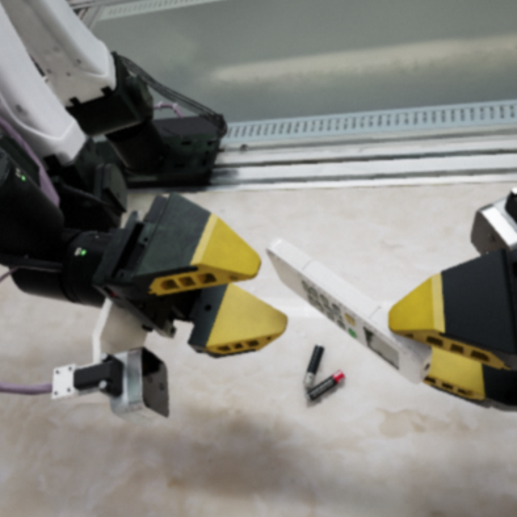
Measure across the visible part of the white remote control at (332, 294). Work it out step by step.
Physical span ≈ 12.9 cm
Opposite edges: (270, 246), (430, 370)
Span in the image = √((430 - 270)² + (370 - 246)²) = 202 px
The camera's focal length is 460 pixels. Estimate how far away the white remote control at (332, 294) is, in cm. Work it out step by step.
Depth = focal length · physical span / span in the image = 460 · 12.9 / 202 = 29.4 cm
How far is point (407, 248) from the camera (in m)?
0.498
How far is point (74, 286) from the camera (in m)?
0.329
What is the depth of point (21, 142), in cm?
33.0
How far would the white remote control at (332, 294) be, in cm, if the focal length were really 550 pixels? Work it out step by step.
Depth = focal length · physical span / span in the image = 550 · 12.9 / 202 = 35.1 cm
